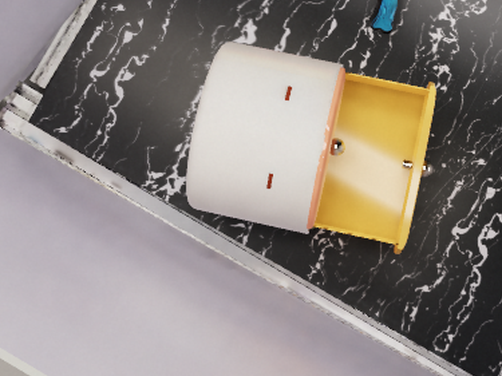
| the round drawer cabinet est. width | 0.2 metres |
| range to the round drawer cabinet | 1.2 metres |
| length of the round drawer cabinet | 0.3 metres |
